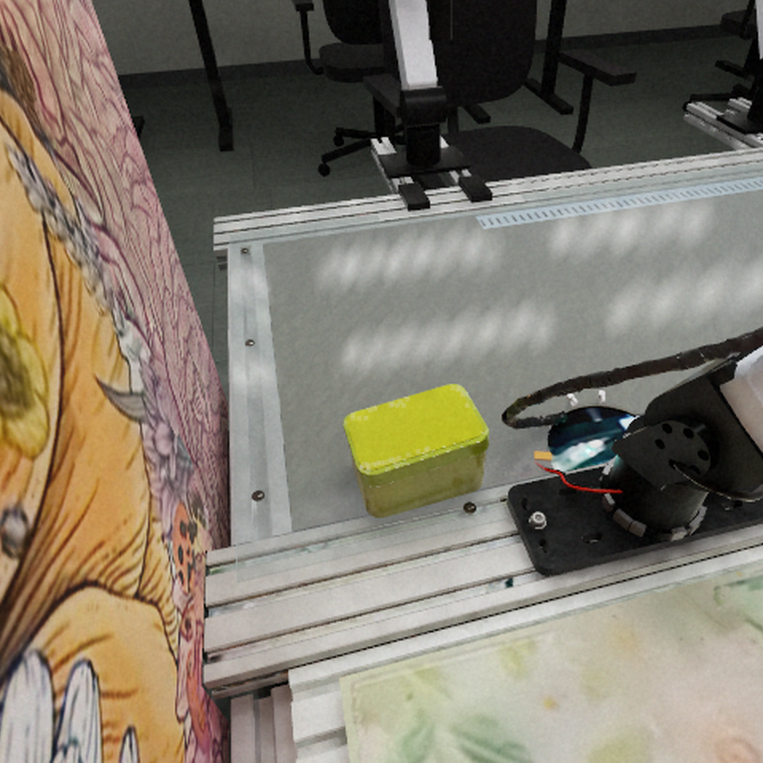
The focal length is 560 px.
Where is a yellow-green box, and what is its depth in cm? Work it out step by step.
Pixel: (445, 475)
Edges: (358, 484), (482, 484)
Apparent size = 482 − 358 = 124 px
Actual size ≈ 9.4 cm
Distance from the camera = focal length × actual size ÷ apparent size = 560 × 9.4 ÷ 124 = 42.5 cm
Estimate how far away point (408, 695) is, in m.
0.327
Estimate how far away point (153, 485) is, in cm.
31.2
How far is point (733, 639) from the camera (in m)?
0.347
